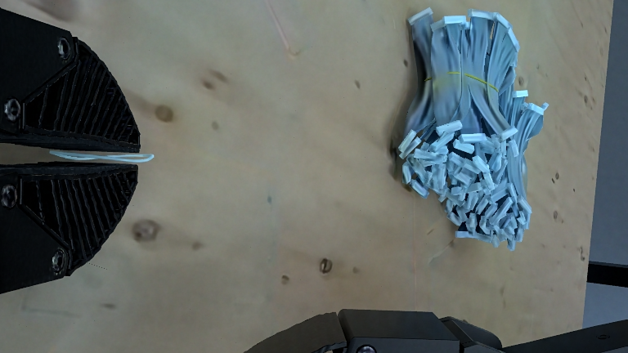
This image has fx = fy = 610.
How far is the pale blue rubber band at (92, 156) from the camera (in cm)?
19.9
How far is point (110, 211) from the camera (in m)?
0.173
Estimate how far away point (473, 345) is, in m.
0.159
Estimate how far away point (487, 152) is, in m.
0.354
